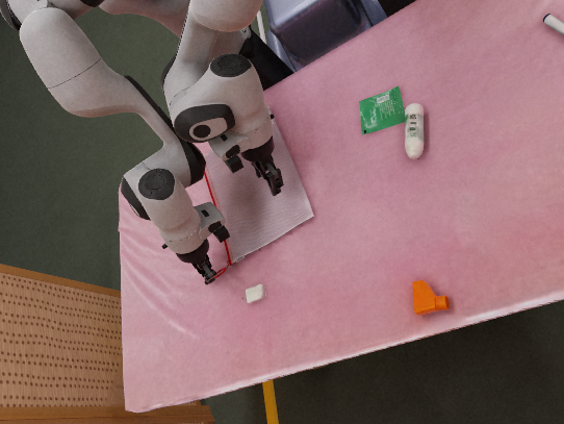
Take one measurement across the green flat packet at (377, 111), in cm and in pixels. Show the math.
Physical span ≈ 9.5 cm
Edge pixels: (360, 117), (402, 103)
Span in the image = √((402 - 360)² + (117 - 103)²) = 44 px
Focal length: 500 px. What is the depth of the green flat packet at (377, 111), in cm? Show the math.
Distance = focal length · physical span / span in the image = 500 · 9.5 / 44 = 108.0 cm
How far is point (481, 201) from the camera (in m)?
0.910
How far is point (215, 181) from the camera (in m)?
1.305
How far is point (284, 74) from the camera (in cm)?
156.4
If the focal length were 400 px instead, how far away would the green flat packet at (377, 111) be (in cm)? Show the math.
Distance = focal length · physical span / span in the image = 400 · 9.5 / 44 = 86.4 cm
